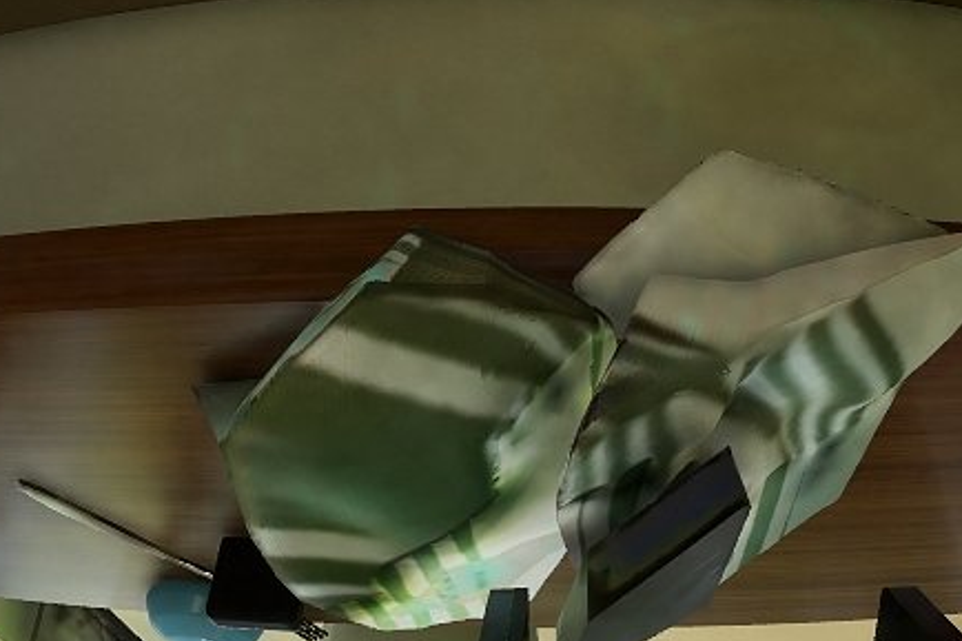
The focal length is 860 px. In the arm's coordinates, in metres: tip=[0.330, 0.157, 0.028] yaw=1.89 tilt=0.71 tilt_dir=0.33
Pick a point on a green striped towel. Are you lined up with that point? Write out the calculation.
Green striped towel: pixel (763, 256)
Going straight down, the gripper lands at: (661, 229)
Gap right in the picture ≈ 0.030 m
Gap up in the picture ≈ -0.005 m
Picture right, in the arm's axes = (cos(yaw), sin(yaw)) = (cos(1.89), sin(1.89)) = (-0.314, 0.949)
Picture up, in the arm's axes = (-sin(yaw), cos(yaw)) = (-0.949, -0.314)
Move = gap right × picture right + gap up × picture up = 0.030 × (-0.314, 0.949) + (-0.005) × (-0.949, -0.314) = (-0.005, 0.030) m
Goal = tip + move = (0.330, 0.157) + (-0.005, 0.030) = (0.325, 0.187) m
Distance to move = √((-0.005)² + 0.030²) = 0.030 m
Lined up (within 0.02 m)? 0.030 ≥ 0.02, so no
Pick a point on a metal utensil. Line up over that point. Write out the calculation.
Metal utensil: pixel (147, 544)
Going straight down, the gripper lands at: (661, 229)
Gap right in the picture ≈ -0.224 m
Gap up in the picture ≈ -0.187 m
Picture right, in the arm's axes = (cos(yaw), sin(yaw)) = (cos(1.89), sin(1.89)) = (-0.314, 0.949)
Picture up, in the arm's axes = (-sin(yaw), cos(yaw)) = (-0.949, -0.314)
Move = gap right × picture right + gap up × picture up = -0.224 × (-0.314, 0.949) + (-0.187) × (-0.949, -0.314) = (0.248, -0.154) m
Goal = tip + move = (0.330, 0.157) + (0.248, -0.154) = (0.578, 0.003) m
Distance to move = √(0.248² + (-0.154)²) = 0.292 m
Lined up to begin with (within 0.02 m)? 0.292 ≥ 0.02, so no
